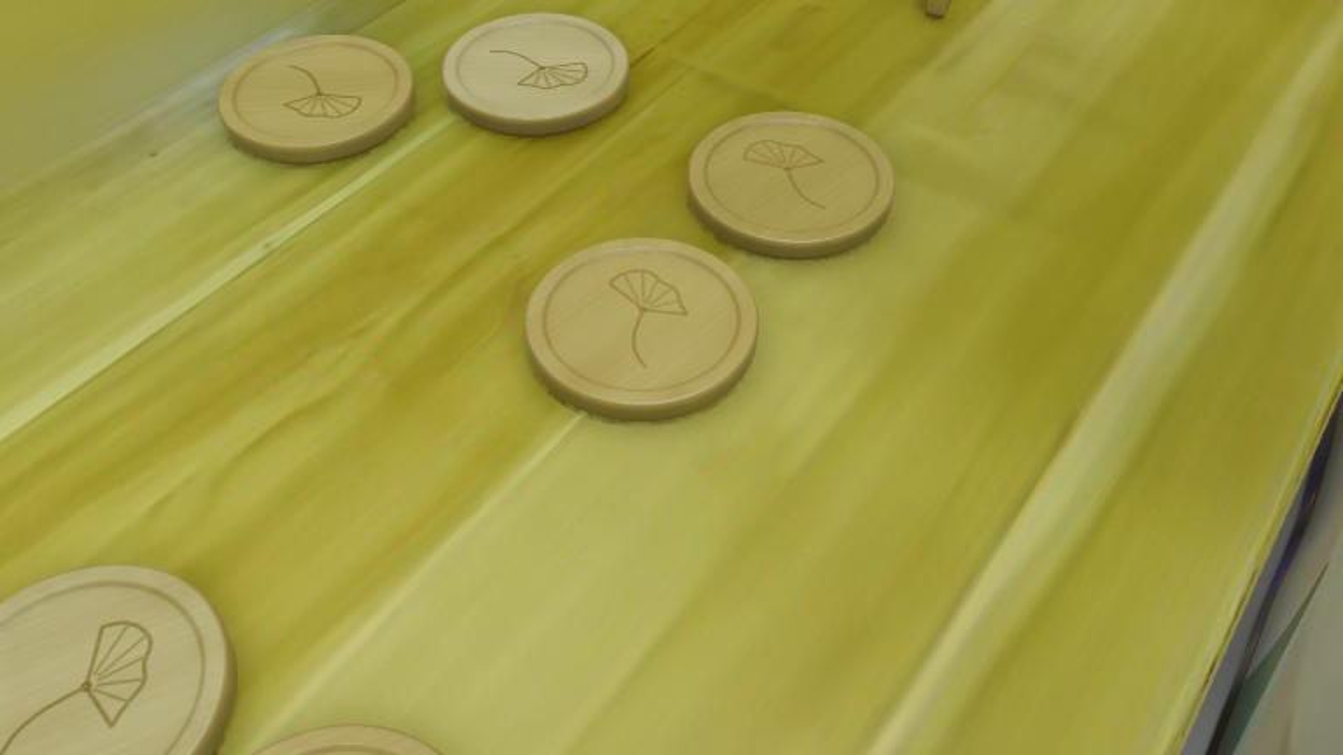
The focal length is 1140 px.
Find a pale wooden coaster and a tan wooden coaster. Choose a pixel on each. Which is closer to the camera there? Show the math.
Pale wooden coaster: at (591, 74), depth ≈ 46.3 cm
Tan wooden coaster: at (766, 179), depth ≈ 42.0 cm
Comparison: 42.0 < 46.3
Closer to the camera: tan wooden coaster
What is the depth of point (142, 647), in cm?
29.5
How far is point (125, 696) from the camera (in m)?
0.29
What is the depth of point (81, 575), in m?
0.31
